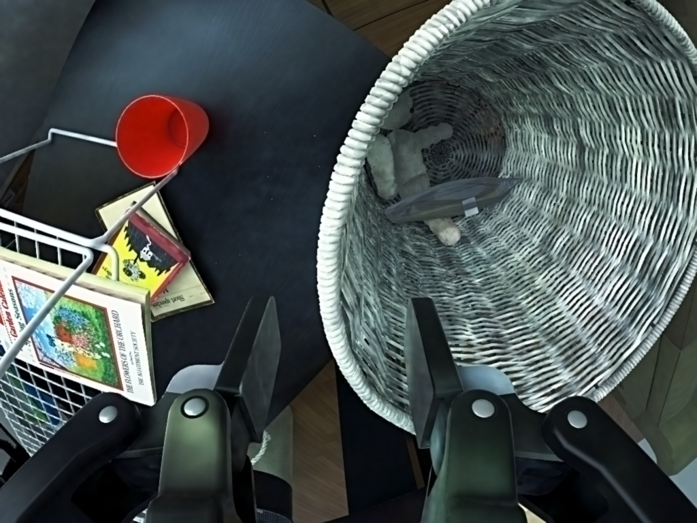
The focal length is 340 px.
nearer item, the grey wicker basket @ (460, 37) vs the red cup @ (175, 135)	the grey wicker basket
nearer item, the grey translucent packet @ (463, 190) vs the white wire shelf @ (63, 290)	the white wire shelf
nearer item, pixel (230, 242) vs pixel (318, 252)	pixel (318, 252)
nearer item, pixel (342, 431) vs pixel (72, 214)	pixel (72, 214)
nearer item, pixel (397, 485) vs pixel (391, 110)	pixel (391, 110)
the white wire shelf @ (63, 290)–pixel (342, 431) distance	72 cm
pixel (169, 367) range from camera	51 cm
